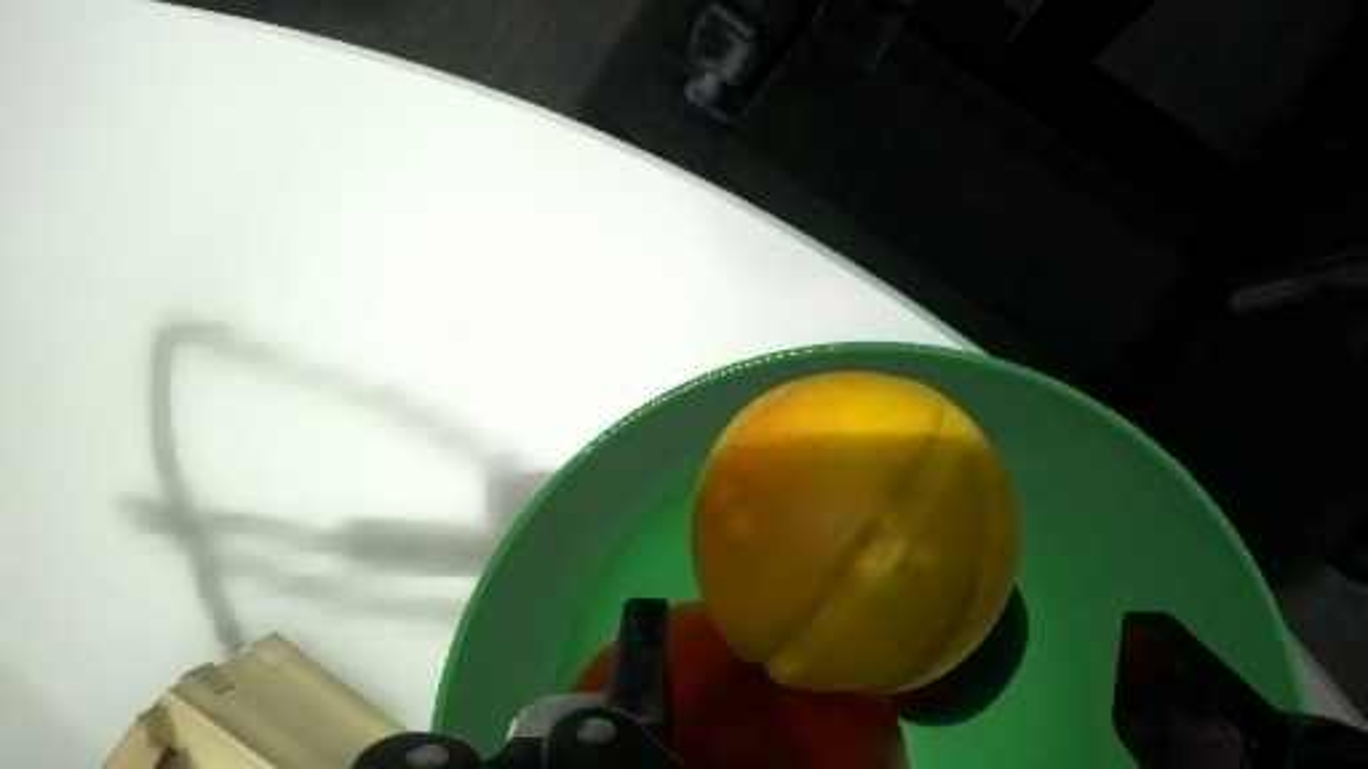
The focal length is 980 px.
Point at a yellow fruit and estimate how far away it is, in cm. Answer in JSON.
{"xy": [853, 505], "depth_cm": 15.8}
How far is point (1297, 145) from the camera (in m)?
1.009
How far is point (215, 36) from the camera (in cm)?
25.6
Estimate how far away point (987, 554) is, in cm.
16.2
